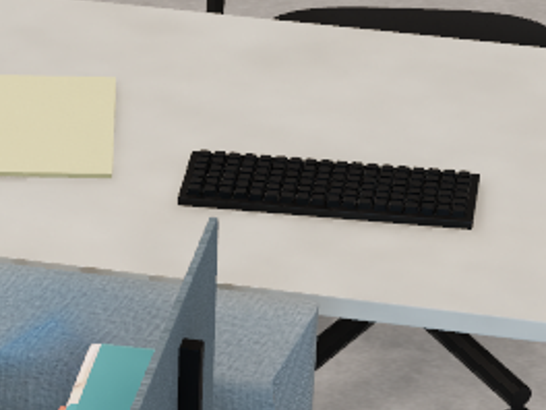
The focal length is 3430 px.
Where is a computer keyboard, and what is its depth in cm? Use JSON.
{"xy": [238, 177], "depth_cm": 422.1}
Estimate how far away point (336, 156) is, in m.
4.315
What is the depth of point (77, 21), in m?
4.657
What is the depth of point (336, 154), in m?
4.320
